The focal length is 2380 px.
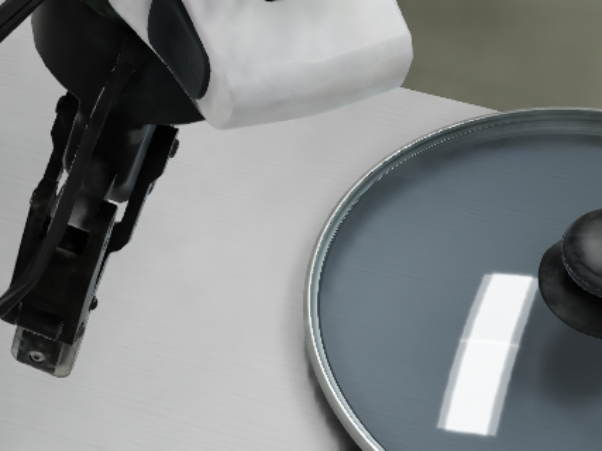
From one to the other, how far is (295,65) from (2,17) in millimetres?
81

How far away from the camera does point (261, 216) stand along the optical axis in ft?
3.36

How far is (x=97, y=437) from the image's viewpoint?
3.073ft

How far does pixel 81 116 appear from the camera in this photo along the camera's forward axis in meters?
0.73

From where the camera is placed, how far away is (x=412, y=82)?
243.1 cm

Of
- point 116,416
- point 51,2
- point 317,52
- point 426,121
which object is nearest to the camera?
point 317,52

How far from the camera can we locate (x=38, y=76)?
1.07 metres

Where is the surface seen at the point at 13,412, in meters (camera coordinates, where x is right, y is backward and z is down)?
(-0.114, -0.943, 0.074)

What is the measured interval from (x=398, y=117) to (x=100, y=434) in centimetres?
22.4

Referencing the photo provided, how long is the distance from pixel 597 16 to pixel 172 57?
189.1 centimetres

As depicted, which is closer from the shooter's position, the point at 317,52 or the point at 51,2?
the point at 317,52

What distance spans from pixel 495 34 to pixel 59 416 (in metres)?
1.60

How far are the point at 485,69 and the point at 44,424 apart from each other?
5.112 ft

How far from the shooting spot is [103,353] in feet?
3.17

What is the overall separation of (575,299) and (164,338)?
0.17 m

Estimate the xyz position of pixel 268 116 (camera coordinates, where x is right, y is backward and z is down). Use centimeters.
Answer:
(-0.9, -66.2, -3.0)

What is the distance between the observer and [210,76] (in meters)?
0.66

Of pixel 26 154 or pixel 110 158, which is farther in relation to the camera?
pixel 26 154

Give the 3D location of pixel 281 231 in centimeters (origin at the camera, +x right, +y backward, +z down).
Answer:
(-0.8, -101.9, 0.3)

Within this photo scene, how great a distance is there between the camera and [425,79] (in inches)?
95.87

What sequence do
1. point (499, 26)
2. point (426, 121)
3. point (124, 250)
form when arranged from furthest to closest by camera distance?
1. point (499, 26)
2. point (426, 121)
3. point (124, 250)

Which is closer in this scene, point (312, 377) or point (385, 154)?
point (312, 377)

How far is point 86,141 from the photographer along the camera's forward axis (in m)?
0.69
